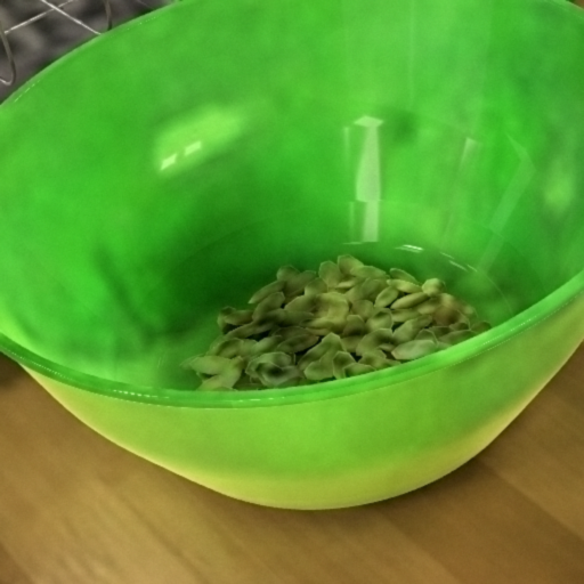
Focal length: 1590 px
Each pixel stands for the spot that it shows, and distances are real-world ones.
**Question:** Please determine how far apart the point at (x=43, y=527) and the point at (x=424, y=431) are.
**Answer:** 4.1in

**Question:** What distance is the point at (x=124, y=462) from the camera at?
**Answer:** 14.9in

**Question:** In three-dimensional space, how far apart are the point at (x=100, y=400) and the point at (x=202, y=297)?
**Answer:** 4.4in

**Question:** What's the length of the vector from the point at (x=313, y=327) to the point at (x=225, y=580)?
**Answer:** 2.9in

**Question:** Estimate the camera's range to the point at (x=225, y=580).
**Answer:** 13.5in

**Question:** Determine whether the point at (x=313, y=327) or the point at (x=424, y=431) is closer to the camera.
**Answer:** the point at (x=424, y=431)

